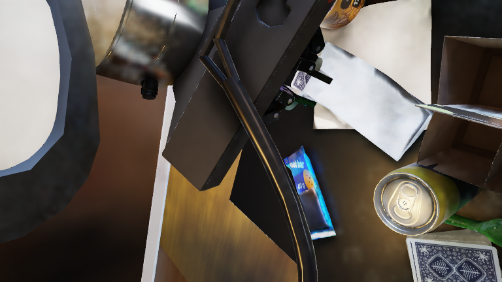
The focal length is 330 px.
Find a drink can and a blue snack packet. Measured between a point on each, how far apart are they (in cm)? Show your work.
Drink can: pixel (427, 191), depth ≈ 26.7 cm
Blue snack packet: pixel (317, 222), depth ≈ 51.1 cm
Gap in the image plane ≈ 9.4 cm
Depth gap = 51.1 - 26.7 = 24.4 cm
Distance = √(gap in the image plane² + depth gap²) = √(9.4² + 24.4²) = 26.1 cm
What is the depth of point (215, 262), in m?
2.114
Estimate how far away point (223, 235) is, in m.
2.012
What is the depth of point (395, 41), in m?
0.409
